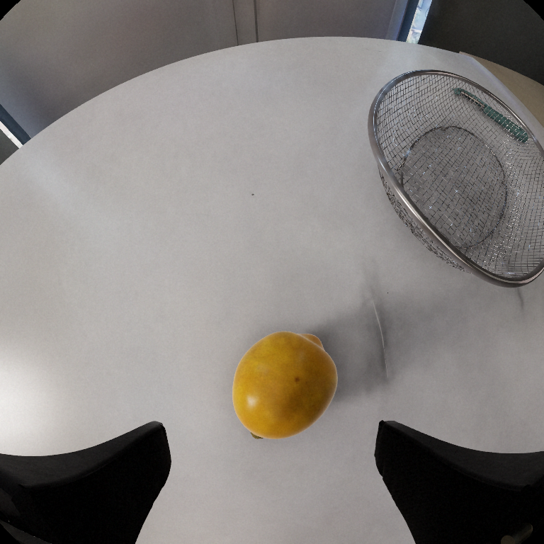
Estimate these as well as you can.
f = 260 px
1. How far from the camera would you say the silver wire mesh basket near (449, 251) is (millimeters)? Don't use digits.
one hundred twenty millimetres
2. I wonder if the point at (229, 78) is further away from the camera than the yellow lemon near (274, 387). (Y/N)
Y
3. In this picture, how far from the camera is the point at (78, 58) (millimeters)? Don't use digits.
four hundred eight millimetres
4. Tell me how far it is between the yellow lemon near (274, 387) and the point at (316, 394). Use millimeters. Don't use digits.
twenty-one millimetres
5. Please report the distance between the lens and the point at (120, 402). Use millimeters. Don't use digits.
one hundred fifty-nine millimetres
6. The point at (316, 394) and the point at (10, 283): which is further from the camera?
the point at (10, 283)
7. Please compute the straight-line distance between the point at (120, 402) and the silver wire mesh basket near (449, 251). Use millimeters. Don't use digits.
two hundred fifty-two millimetres
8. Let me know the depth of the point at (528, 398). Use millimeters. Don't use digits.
one hundred forty-two millimetres
